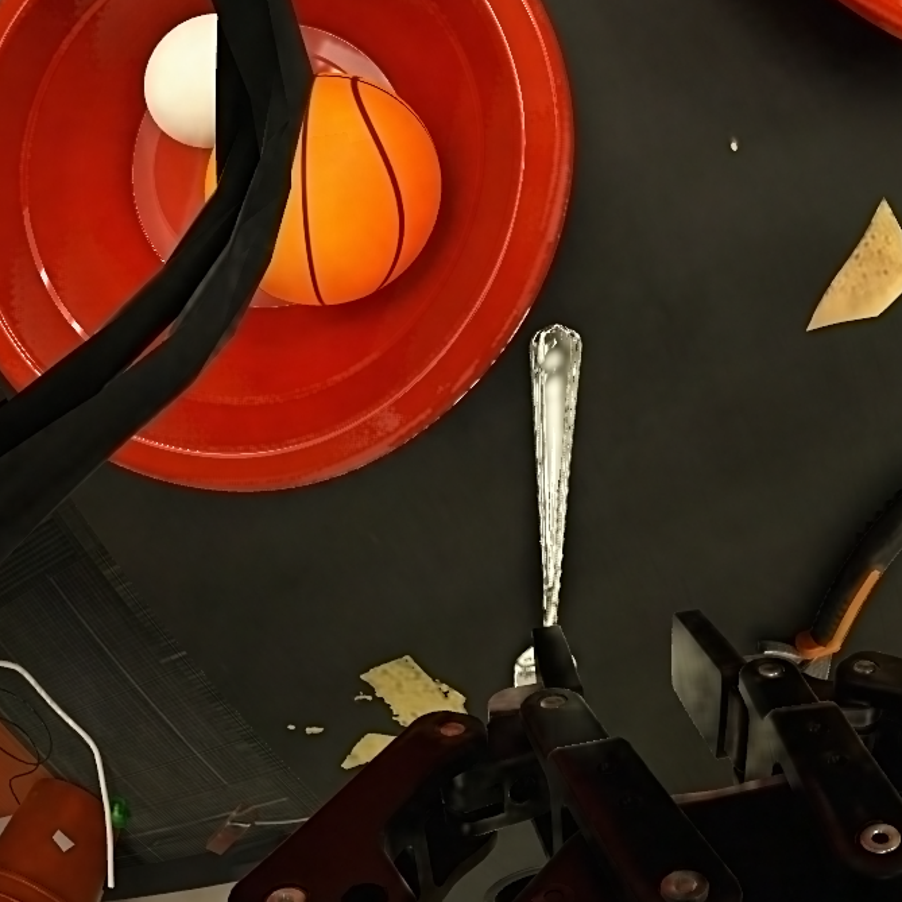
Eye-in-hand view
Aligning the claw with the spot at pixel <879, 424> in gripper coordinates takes 12.0 cm right and 5.1 cm up.
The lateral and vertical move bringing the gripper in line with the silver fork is 0.7 cm left and 4.5 cm up.
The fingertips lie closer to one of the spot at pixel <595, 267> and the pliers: the spot at pixel <595, 267>.
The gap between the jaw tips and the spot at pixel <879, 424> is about 14.9 cm.
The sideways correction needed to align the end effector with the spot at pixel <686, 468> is 4.1 cm right.
